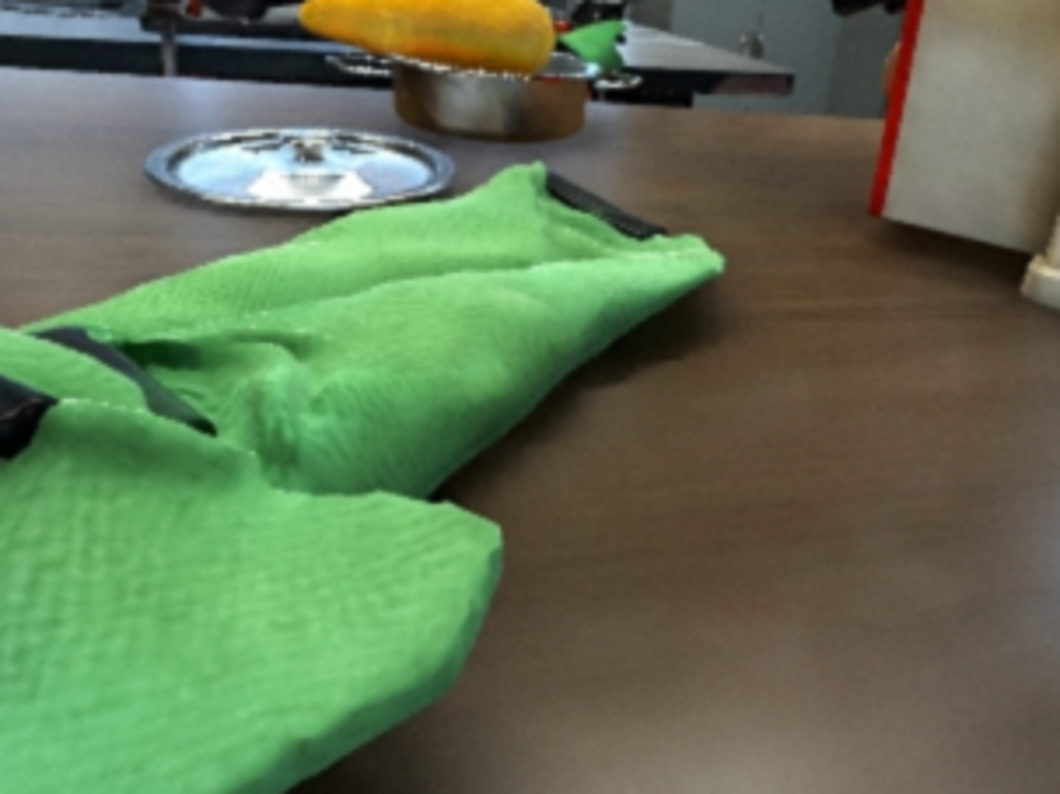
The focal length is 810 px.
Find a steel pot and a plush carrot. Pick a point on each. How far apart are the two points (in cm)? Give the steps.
Steel pot: pixel (453, 113), depth ≈ 34.4 cm
Plush carrot: pixel (428, 19), depth ≈ 34.5 cm
Offset in the image plane ≈ 4.2 cm
Depth offset = 34.5 - 34.4 = 0.1 cm
Straight-line distance = sqrt(offset in the image plane^2 + depth offset^2) = sqrt(4.2^2 + 0.1^2) = 4.2 cm
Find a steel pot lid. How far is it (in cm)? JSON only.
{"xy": [330, 169], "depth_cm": 27.5}
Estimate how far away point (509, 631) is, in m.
0.110
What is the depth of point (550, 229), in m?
0.235
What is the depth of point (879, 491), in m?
0.149
